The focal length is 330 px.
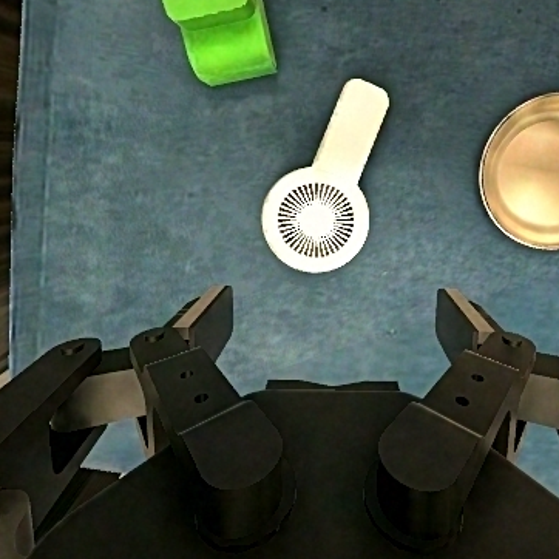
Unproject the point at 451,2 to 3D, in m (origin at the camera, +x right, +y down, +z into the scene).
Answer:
(0.147, -0.238, 0.214)

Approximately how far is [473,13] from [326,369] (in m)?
0.362

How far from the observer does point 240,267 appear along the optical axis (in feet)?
1.117

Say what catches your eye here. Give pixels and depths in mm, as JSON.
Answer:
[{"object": "bright green block", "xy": [229, 34], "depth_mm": 229}, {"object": "metal plate", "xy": [553, 184], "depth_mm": 252}]

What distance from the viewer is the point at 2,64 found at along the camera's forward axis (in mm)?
382

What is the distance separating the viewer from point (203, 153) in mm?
305

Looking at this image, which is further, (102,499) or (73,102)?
(73,102)

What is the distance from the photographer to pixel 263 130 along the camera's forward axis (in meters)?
0.287

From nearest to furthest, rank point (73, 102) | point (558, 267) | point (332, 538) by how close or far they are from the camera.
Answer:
point (332, 538) → point (558, 267) → point (73, 102)

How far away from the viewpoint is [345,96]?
24.3cm

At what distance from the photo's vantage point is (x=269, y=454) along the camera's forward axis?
0.058 m

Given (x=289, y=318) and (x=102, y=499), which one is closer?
(x=102, y=499)

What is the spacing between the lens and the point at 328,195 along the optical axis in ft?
0.874

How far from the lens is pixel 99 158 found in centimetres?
32.5

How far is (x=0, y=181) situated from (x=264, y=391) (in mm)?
500

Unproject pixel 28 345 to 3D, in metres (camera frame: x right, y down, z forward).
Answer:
(-0.235, 0.048, 0.407)

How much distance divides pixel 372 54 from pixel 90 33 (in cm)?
24.9
